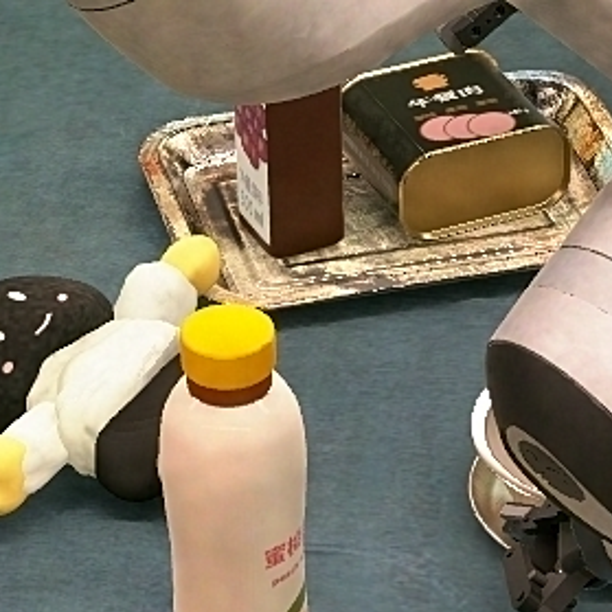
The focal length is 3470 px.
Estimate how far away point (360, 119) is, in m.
1.836
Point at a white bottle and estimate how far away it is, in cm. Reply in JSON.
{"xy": [253, 512], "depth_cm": 140.9}
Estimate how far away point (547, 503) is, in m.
1.502
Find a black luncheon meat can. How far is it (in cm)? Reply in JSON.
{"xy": [413, 123], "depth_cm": 181.8}
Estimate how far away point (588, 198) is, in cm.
186.0
